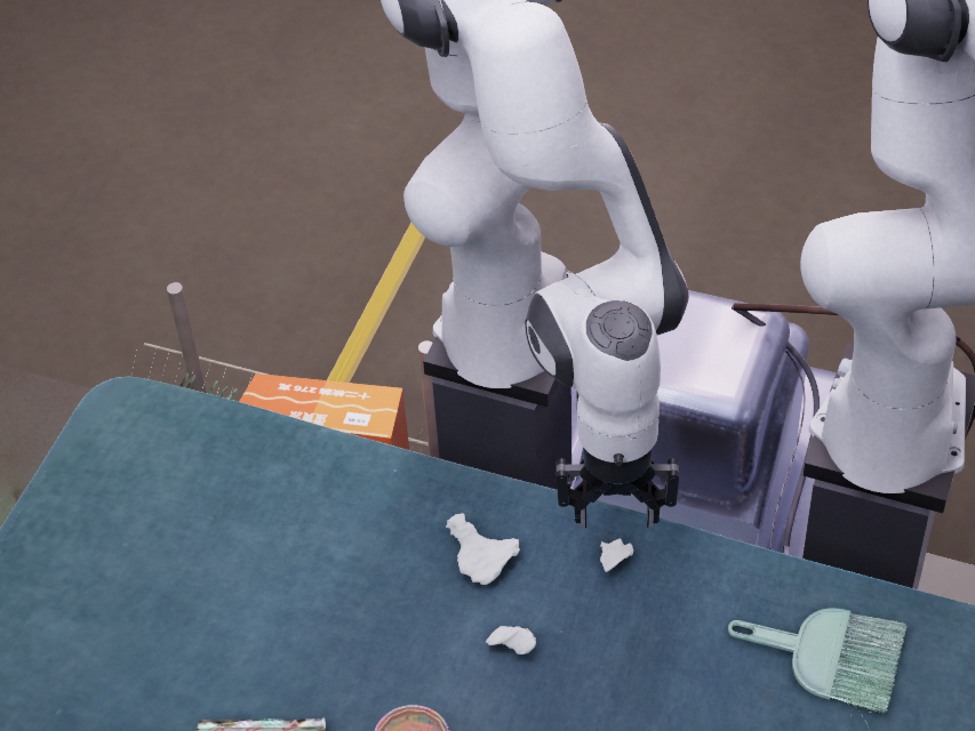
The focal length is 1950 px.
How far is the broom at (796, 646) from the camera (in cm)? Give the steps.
Real span ~ 19.1 cm
Opposite edges: (728, 631), (897, 668)
Apparent span = sqrt((897 - 728)**2 + (668 - 631)**2) = 173 px
Distance from the camera = focal length * real span / apparent span = 1950 * 19.1 / 173 = 215.3 cm
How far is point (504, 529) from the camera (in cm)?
236.6
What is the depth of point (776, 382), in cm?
251.6
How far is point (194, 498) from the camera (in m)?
2.43
